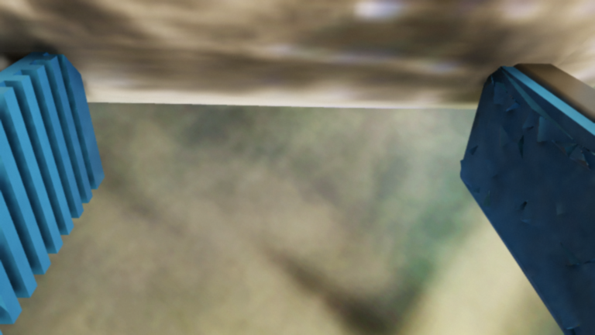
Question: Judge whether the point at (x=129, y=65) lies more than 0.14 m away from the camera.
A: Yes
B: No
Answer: B

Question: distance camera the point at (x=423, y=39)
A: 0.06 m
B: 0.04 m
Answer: A

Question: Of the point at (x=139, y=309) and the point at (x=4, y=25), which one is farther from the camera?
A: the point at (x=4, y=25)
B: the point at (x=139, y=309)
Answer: B

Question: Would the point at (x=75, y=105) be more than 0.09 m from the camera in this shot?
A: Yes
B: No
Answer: B

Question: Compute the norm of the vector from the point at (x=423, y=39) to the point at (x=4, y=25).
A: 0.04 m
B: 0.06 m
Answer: B

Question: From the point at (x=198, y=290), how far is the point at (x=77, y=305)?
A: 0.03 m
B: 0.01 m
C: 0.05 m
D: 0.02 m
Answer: A

